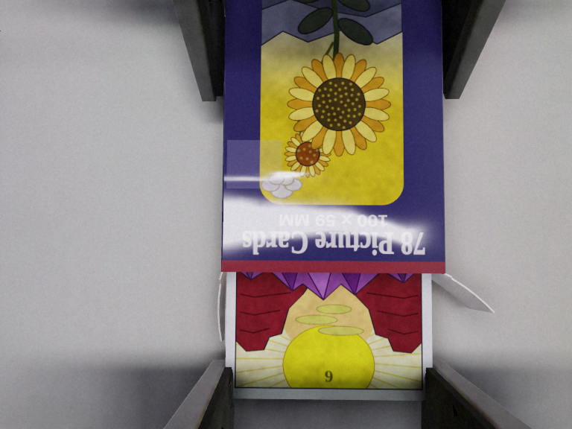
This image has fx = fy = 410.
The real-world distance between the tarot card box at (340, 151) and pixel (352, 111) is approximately 0.4 inches.
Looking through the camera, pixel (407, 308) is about 4.6 inches away.
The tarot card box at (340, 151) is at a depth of 4.3 inches.
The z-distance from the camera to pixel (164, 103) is 5.5 inches.
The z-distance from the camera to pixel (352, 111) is 4.4 inches.
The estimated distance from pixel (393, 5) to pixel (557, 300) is 4.2 inches.
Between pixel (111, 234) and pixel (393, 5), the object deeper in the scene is pixel (111, 234).
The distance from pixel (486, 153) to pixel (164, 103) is 4.3 inches.
